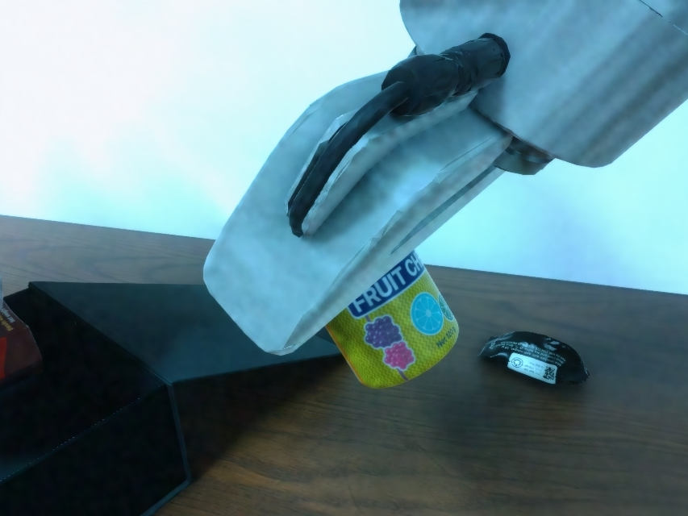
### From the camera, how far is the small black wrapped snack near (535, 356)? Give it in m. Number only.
0.408

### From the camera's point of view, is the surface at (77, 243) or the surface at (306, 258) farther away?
surface at (77, 243)

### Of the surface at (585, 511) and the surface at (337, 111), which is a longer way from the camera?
surface at (585, 511)

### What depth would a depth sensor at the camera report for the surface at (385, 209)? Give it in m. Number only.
0.107

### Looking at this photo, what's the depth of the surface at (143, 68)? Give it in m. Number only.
0.676

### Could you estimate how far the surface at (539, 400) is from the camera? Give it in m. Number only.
0.386

